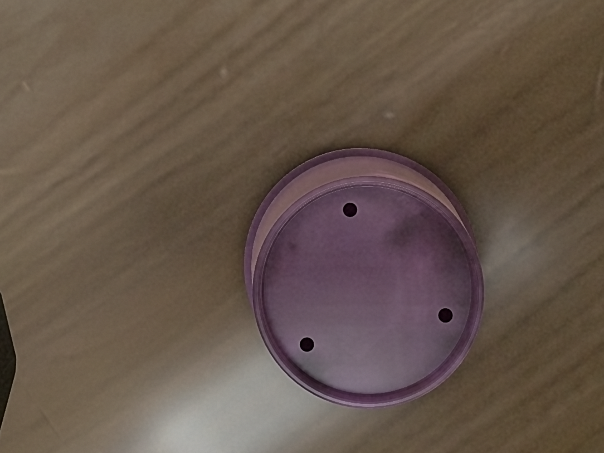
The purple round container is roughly 4.9 centimeters across.
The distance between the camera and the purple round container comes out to 18.2 centimeters.
